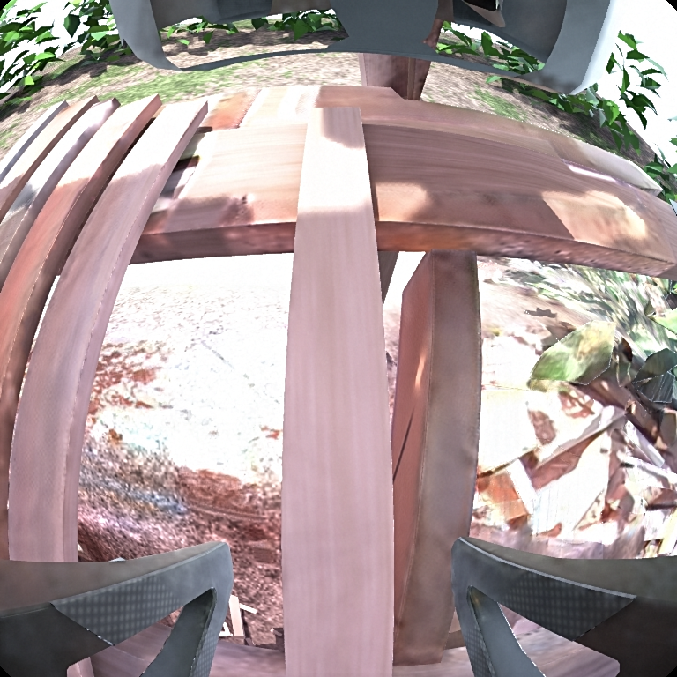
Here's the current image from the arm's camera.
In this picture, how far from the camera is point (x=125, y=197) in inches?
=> Roughly 5.7 inches.
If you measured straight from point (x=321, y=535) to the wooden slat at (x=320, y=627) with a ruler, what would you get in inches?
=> Roughly 1.4 inches.
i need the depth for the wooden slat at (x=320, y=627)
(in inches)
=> Roughly 3.0 inches.
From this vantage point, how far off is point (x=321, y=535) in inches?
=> Roughly 3.6 inches.
